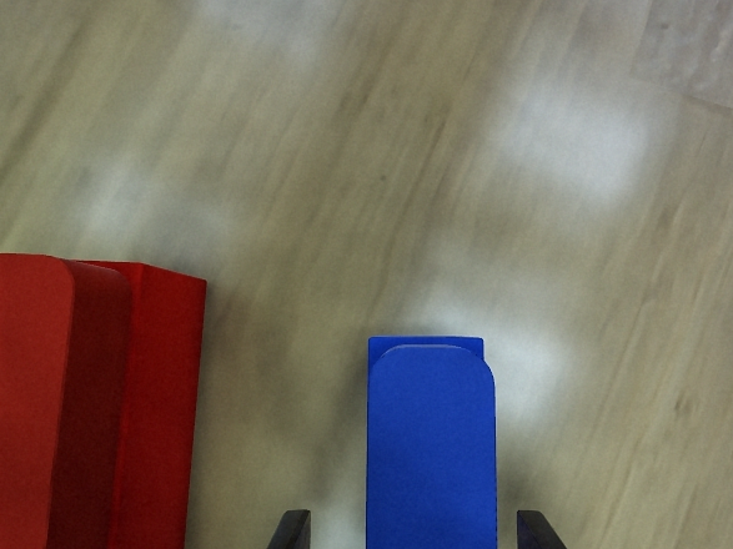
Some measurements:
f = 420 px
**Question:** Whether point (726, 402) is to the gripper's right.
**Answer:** Yes.

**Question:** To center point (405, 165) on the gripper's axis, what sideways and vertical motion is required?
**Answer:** Left 2 mm / up 124 mm.

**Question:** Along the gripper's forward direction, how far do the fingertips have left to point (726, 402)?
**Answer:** 20 mm.

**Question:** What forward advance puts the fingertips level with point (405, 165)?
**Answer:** 23 mm.

